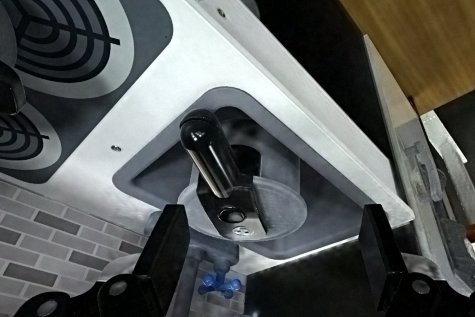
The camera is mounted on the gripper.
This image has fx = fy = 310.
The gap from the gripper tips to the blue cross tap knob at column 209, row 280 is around 25.7 cm.
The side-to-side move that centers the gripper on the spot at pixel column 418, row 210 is 17.3 cm to the right.
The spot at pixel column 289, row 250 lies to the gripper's right.
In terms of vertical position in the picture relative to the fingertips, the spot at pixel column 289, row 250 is further down.
